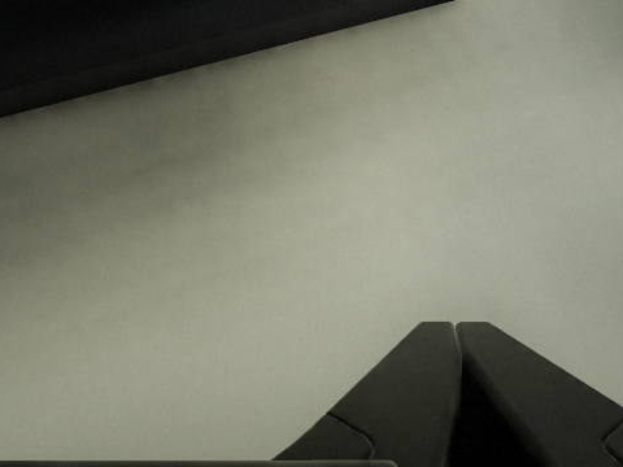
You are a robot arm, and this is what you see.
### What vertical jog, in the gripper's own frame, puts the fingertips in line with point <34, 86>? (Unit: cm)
2.3 up

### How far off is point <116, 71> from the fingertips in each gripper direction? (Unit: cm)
5.7 left, 2.4 up, 6.6 forward

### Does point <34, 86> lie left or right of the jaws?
left

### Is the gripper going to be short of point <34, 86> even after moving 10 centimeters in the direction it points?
No.

